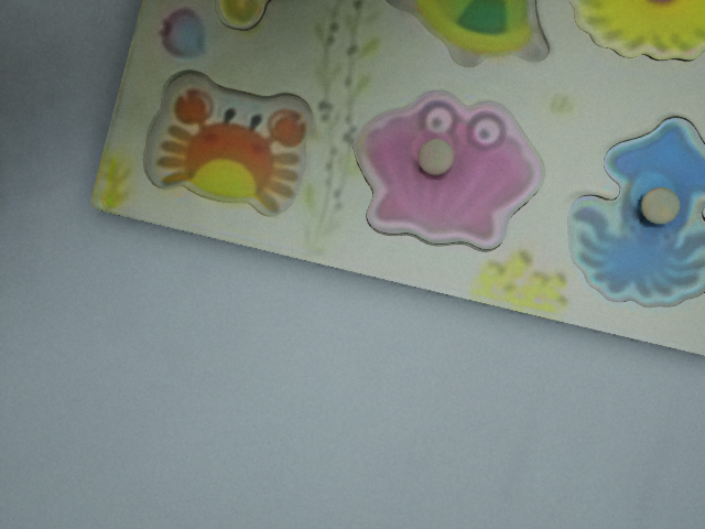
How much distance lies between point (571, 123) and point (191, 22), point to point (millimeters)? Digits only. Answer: 140
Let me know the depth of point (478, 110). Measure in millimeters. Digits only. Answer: 307
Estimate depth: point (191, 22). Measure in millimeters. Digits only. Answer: 320
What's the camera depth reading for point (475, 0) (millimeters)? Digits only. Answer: 313
